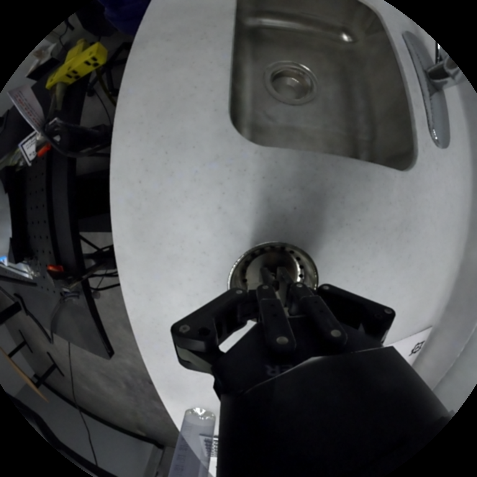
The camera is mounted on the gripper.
What's the approach distance from the fingertips to the water bottle @ 202,420? -> 11 mm.
How far do I shift left or right to line up with the water bottle @ 202,420? -> Left 105 mm.
How far is the water bottle @ 202,420 from the tool's pointing line, up or down, in the wrist camera image? -> Down 357 mm.
